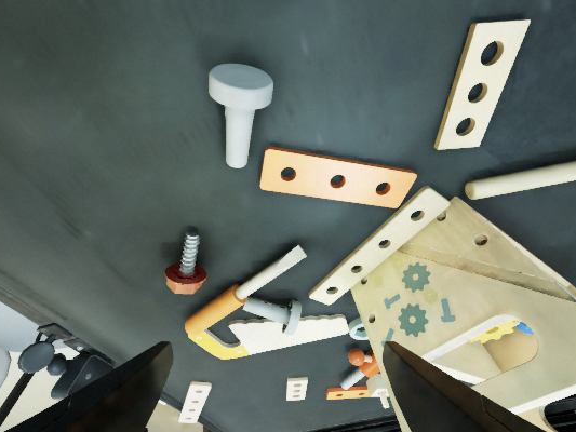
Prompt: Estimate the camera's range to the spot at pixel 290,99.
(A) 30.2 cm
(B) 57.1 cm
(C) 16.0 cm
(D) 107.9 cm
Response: (C)

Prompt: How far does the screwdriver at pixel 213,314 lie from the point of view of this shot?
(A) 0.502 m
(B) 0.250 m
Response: (B)

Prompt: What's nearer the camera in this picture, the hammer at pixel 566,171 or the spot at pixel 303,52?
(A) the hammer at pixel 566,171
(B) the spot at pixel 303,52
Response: (B)

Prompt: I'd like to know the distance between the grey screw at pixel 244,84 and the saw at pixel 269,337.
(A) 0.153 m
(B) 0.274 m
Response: (B)

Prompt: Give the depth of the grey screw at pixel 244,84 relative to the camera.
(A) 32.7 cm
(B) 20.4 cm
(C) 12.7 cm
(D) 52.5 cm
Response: (C)

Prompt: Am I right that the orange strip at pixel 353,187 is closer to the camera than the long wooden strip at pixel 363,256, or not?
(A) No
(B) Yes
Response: (B)

